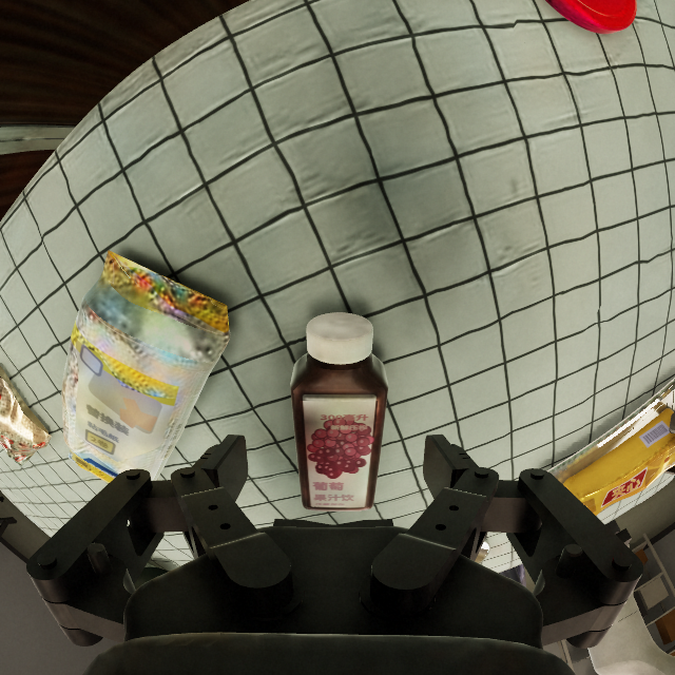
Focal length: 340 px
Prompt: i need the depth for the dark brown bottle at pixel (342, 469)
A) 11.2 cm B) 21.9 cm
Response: B

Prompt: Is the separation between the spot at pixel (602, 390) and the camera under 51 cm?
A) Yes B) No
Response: A

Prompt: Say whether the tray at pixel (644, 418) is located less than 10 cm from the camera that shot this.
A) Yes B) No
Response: B

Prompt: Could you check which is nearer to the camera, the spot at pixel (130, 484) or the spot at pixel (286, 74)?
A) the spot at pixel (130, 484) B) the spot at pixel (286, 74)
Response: A

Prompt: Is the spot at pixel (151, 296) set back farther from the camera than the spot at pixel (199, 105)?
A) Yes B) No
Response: A

